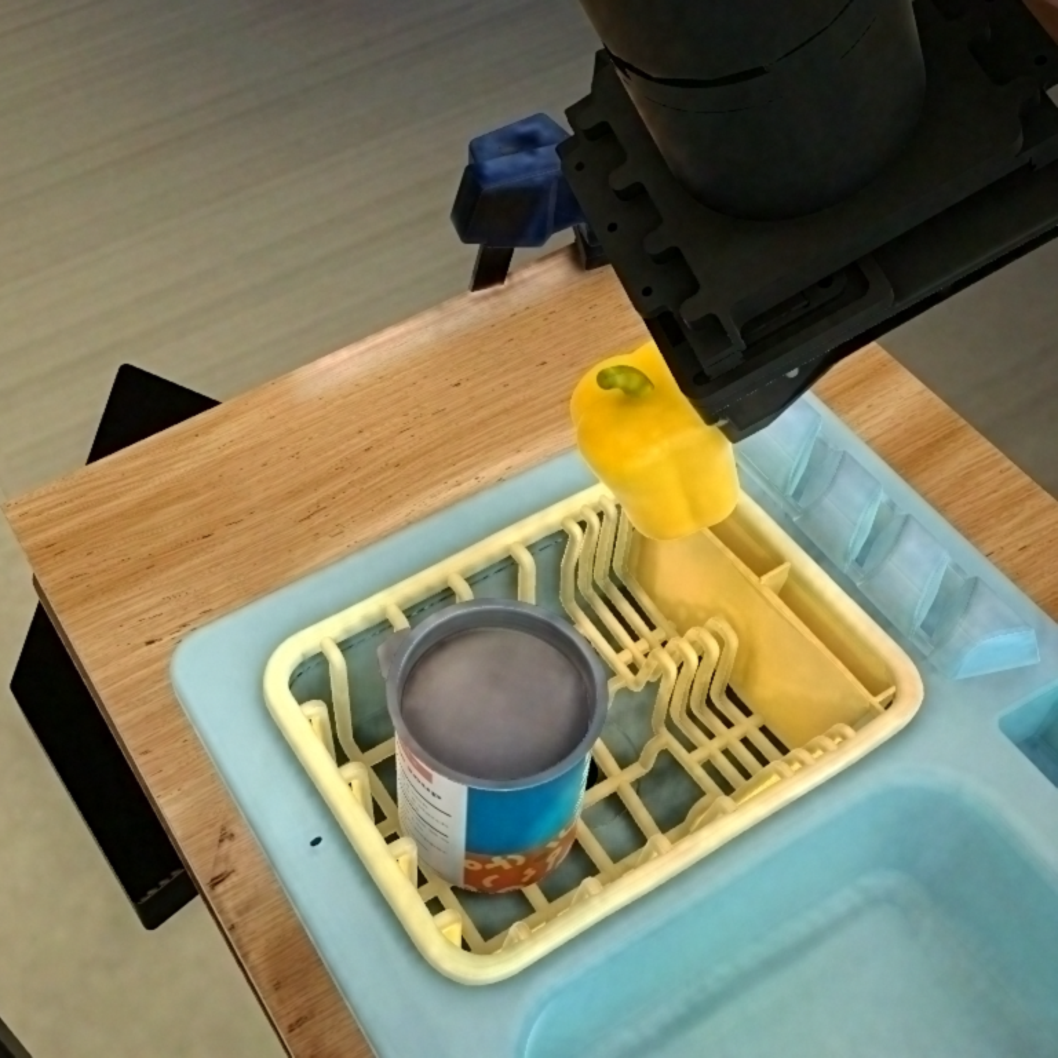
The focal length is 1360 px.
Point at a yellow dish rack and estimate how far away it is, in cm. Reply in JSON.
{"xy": [736, 576], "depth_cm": 47.1}
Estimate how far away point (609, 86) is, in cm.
32.8
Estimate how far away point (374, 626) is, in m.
0.468
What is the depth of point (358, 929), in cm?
40.5
